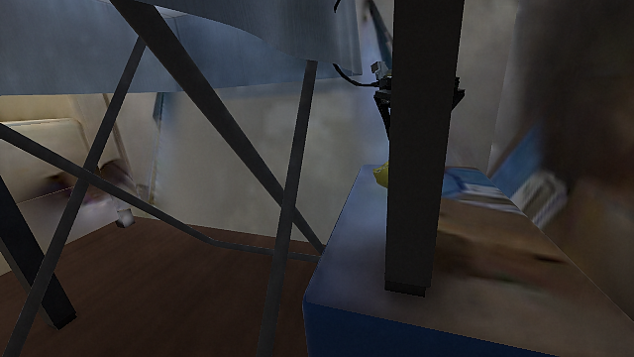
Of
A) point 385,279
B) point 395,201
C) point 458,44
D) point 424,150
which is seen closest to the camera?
point 458,44

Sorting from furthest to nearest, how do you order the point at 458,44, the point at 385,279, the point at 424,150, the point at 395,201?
1. the point at 385,279
2. the point at 395,201
3. the point at 424,150
4. the point at 458,44

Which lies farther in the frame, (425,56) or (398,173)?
(398,173)

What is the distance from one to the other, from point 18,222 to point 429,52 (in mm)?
821

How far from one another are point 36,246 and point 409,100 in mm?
822

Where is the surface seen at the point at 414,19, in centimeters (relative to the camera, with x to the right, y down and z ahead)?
(6.5, -10.6, 15.7)

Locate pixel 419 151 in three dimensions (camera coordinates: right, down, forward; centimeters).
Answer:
(8.0, -2.1, 18.5)

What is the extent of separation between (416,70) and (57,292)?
886 millimetres

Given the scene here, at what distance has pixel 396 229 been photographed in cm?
21.4

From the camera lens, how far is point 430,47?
16.0 centimetres

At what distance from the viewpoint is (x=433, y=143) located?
0.18m

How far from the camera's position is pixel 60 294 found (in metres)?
0.58

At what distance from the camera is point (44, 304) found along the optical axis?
55.3cm

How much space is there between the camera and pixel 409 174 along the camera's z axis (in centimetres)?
19.3

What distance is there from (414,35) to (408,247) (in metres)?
0.17

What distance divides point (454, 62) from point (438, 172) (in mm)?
78

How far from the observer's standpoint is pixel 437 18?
154 millimetres

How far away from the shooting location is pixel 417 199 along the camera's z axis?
0.653 ft

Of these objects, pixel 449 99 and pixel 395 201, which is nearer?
pixel 449 99

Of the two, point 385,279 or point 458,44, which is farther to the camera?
point 385,279

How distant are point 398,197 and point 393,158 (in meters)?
0.04

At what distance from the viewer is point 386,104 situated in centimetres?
40.3

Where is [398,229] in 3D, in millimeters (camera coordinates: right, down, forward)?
(74, 46, 214)
